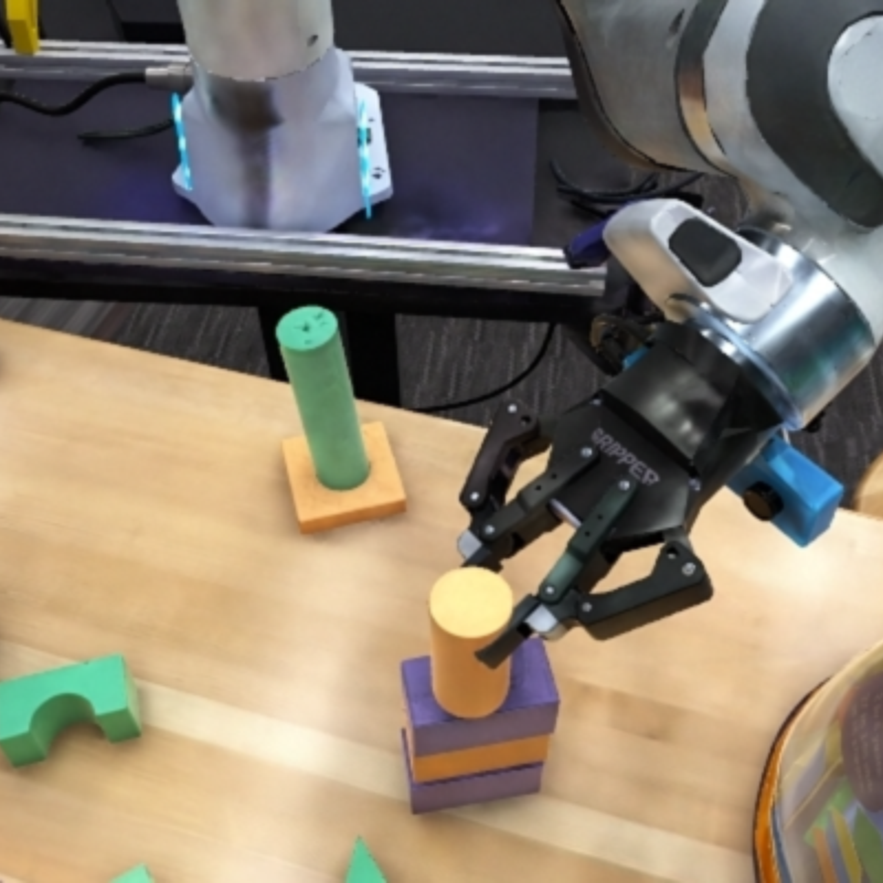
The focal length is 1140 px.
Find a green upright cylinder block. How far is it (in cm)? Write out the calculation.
Position in the image: (305, 352)
Opposite edges: (296, 405), (352, 392)
Size in pixels = √((352 − 296)² + (405 − 392)²) = 57 px
True size ≈ 3.7 cm
Depth = focal length × true size / size in pixels = 1140 × 3.7 / 57 = 74.0 cm
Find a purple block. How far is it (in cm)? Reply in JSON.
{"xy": [427, 800], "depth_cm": 64.1}
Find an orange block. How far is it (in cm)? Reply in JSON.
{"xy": [541, 742], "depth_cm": 61.5}
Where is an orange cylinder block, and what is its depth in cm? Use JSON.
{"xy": [462, 683], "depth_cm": 53.1}
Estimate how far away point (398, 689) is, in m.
0.70
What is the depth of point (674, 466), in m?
0.51
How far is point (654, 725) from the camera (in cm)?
68.8
